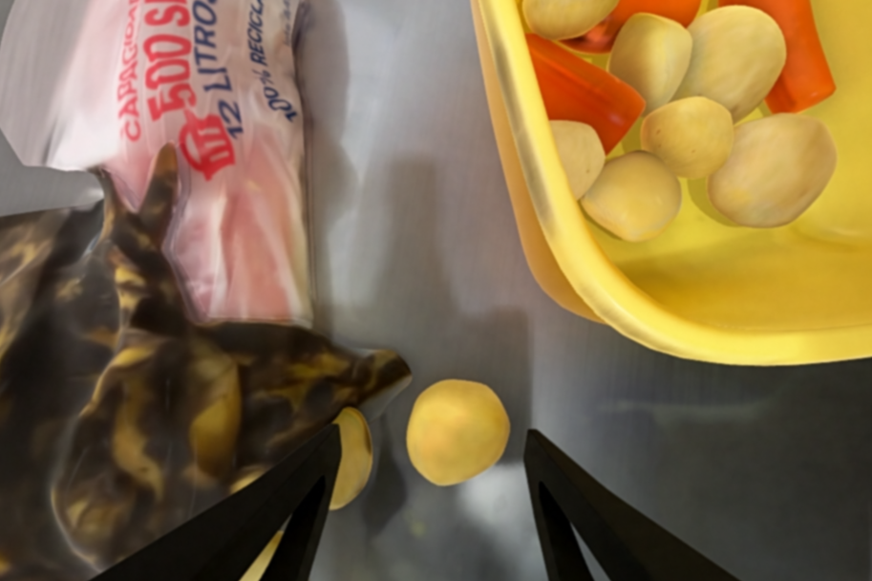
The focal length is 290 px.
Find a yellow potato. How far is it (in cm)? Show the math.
Pixel: (460, 416)
Opposite edges: (408, 453), (503, 406)
Size in the image = √((503 - 408)² + (453 - 406)²) = 106 px
Physical size ≈ 4.5 cm
Depth = focal length · physical size / size in the image = 290 · 4.5 / 106 = 12.3 cm
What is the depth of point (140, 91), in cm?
11.9
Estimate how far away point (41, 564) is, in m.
0.108
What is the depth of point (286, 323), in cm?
14.0
